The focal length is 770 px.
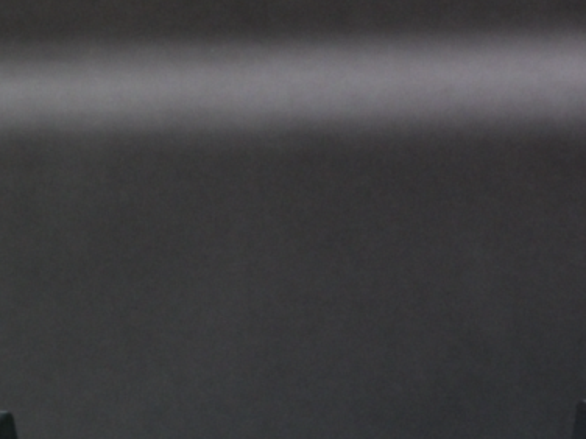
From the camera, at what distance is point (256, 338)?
1.994 feet

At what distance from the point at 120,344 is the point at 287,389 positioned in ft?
0.448

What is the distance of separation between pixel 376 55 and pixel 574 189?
229 millimetres

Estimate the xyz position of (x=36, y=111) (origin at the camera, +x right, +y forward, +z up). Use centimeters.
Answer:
(-24.1, 73.1, 10.2)

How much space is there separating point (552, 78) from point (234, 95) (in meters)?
0.305

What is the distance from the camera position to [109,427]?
1.899ft

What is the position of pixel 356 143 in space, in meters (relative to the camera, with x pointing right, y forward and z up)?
(0.058, 0.696, 0.069)

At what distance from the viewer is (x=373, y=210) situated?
660 millimetres

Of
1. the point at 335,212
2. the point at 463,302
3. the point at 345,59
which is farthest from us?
the point at 345,59

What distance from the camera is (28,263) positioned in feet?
2.134

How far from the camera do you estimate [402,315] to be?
2.006 feet

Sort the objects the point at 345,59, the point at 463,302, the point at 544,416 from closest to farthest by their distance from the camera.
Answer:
the point at 544,416
the point at 463,302
the point at 345,59

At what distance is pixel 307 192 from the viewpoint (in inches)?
26.49

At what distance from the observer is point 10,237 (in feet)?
2.179

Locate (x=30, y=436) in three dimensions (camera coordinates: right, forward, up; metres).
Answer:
(-0.193, 0.578, -0.160)

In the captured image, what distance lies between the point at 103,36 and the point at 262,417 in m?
0.422

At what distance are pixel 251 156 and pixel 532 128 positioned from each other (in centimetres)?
25.8

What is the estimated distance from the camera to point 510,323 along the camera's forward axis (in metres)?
0.604

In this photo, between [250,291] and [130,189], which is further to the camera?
[130,189]

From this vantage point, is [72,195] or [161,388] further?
[72,195]

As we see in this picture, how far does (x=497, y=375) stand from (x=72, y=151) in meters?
0.418

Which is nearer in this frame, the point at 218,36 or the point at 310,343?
the point at 310,343

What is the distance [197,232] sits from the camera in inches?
25.90
